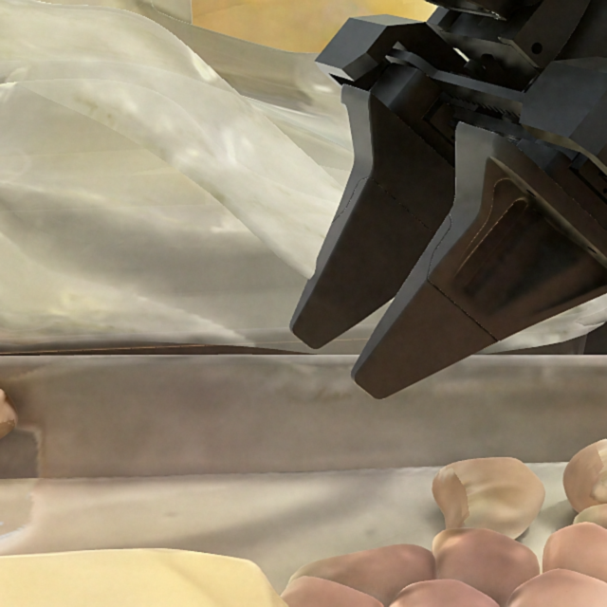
**Could you estimate how far the surface at (x=35, y=450) is from the camera, in cm? No need to be exact.**
56 centimetres

**depth from camera for the wonton at (x=510, y=494)
(Unit: cm) No need to be exact.**
48 centimetres

**Is the distance from the camera to the surface at (x=427, y=355) greater than the distance to the surface at (x=83, y=450)? Yes or no?**
No

**Can you tell how far the surface at (x=408, y=347) is from the camera, in cm? No need to be exact.**
44 centimetres

**Tell me the distance from the viewpoint to the surface at (x=256, y=533). (Unit: cm) No need to be exact.**
50 centimetres

**Compute the depth of the surface at (x=272, y=547) in camera coordinates. (Unit: cm) No need to be exact.**
49 centimetres

**Tell me the distance between the surface at (x=427, y=355) and the wonton at (x=510, y=494). (Unit: cm) No need to be exact.**
6 centimetres

**Need depth of the surface at (x=110, y=443) from the camera. (Unit: cm) No need to be exact.**
56 centimetres

